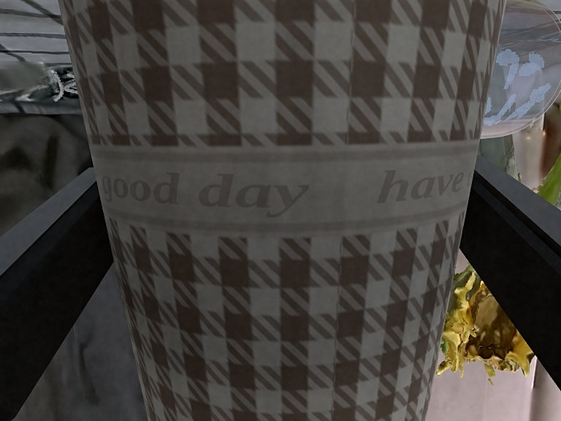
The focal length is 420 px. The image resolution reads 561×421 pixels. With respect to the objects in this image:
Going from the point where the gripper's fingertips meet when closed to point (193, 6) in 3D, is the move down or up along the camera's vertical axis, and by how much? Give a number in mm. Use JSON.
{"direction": "up", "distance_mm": 16}

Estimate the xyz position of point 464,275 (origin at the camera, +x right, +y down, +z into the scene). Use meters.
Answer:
(0.122, 0.043, 0.281)

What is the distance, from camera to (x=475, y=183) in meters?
0.07

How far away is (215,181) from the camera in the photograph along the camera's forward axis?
1.77 inches

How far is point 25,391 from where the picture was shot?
0.05m

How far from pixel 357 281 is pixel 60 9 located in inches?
1.99

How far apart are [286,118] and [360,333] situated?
27mm

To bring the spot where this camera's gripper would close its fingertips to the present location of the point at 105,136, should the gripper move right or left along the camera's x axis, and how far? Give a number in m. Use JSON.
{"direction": "left", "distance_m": 0.022}

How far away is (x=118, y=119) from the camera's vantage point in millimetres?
49

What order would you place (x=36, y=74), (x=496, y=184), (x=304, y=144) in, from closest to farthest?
(x=304, y=144) → (x=496, y=184) → (x=36, y=74)

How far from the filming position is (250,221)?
46mm

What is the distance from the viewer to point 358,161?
45 millimetres

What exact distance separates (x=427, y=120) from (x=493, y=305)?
321 millimetres

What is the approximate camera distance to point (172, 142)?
45 millimetres

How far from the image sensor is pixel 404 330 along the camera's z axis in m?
0.05

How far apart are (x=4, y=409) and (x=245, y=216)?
0.03 metres

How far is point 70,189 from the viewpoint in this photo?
0.07 meters

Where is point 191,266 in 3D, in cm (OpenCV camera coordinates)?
(-1.0, 0.6, 4.9)

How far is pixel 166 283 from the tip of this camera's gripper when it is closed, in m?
0.04

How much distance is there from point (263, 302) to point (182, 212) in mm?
14

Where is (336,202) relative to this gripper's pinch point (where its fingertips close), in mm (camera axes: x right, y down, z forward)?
(5, 2, -38)

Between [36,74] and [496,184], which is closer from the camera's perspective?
[496,184]

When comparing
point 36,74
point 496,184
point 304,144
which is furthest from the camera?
point 36,74

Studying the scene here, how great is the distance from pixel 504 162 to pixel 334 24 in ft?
1.20

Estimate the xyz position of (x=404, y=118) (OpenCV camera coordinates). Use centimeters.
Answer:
(1.3, -1.0, 4.5)

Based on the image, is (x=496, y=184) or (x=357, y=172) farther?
(x=496, y=184)
